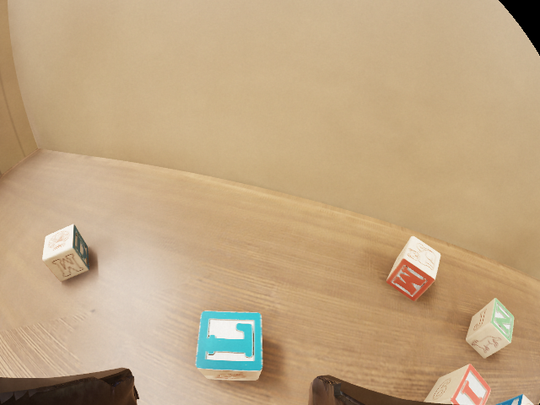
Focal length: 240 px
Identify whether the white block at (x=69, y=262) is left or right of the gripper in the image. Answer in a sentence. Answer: For the white block at (x=69, y=262), it's left.
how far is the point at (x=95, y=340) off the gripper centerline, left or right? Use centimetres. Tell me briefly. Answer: 9.1 cm to the left, approximately.
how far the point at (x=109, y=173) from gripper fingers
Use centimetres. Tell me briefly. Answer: 29.6 cm, roughly.
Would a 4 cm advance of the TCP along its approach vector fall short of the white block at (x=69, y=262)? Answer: Yes
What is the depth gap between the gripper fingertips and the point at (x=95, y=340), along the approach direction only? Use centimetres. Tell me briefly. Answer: Estimated 5.8 cm.
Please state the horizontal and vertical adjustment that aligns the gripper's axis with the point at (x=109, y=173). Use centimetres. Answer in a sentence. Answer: To line the gripper up with the point at (x=109, y=173) in its own frame, it should move 17.2 cm to the left and 12.4 cm up.
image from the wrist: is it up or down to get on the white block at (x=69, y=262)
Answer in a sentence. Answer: Go up to aim at the white block at (x=69, y=262).
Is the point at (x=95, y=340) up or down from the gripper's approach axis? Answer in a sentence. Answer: In the end effector's frame, the vertical direction toward the point at (x=95, y=340) is down.
